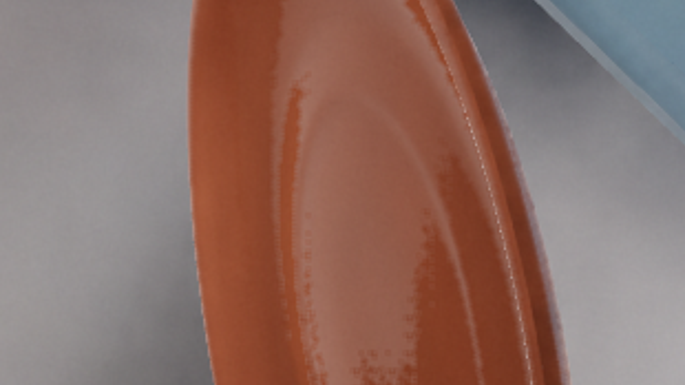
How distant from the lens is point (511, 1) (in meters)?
0.343

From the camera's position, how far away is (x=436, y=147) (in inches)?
4.84

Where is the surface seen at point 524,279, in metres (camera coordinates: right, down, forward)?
(0.012, 0.006, 0.096)

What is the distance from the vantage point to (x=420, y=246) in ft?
0.423

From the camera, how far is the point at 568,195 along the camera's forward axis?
0.348m

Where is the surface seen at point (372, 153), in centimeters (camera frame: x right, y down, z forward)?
(0.3, -0.4, 13.8)

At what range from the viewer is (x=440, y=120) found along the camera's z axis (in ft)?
0.399

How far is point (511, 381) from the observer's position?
115 millimetres

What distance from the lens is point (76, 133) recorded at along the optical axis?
0.341 m

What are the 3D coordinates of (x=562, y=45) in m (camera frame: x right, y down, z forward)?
(0.052, -0.035, 0.344)

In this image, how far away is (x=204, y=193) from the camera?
183 mm

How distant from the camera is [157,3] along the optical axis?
0.339 metres
